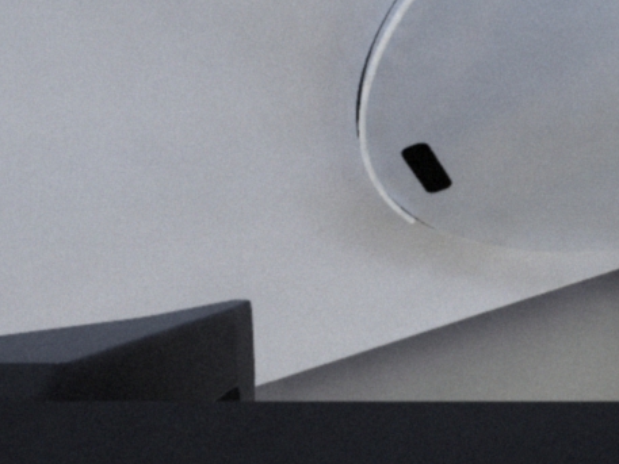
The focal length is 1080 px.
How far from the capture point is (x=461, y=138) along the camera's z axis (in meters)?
0.156

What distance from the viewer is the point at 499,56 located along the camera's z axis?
0.140 metres

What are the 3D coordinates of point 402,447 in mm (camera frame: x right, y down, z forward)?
(6, 13, 64)

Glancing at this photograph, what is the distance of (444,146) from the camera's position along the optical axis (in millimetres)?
157

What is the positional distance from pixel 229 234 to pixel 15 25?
0.185ft

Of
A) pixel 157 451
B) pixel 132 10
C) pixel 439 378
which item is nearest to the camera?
pixel 157 451

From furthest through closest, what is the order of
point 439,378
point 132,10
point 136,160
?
point 439,378, point 136,160, point 132,10

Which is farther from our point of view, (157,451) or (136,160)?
(136,160)

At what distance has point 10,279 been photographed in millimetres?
174

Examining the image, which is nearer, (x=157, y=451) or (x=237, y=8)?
(x=157, y=451)

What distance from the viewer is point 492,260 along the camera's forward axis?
0.194 meters

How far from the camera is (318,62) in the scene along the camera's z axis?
13.9 cm

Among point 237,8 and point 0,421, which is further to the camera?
point 237,8

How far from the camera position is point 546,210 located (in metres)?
0.179

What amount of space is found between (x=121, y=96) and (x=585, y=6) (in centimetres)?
6.0

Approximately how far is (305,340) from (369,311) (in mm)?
15

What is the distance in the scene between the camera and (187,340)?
4.18 inches

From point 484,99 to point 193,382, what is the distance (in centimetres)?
6.2

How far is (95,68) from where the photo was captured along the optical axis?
0.134 metres

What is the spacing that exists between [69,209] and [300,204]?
3.4 centimetres

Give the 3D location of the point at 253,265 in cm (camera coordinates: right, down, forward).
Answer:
(-0.9, 0.6, 18.2)

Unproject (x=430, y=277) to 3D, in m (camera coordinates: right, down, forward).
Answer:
(0.022, 0.008, 0.196)

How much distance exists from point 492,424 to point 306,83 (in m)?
0.084
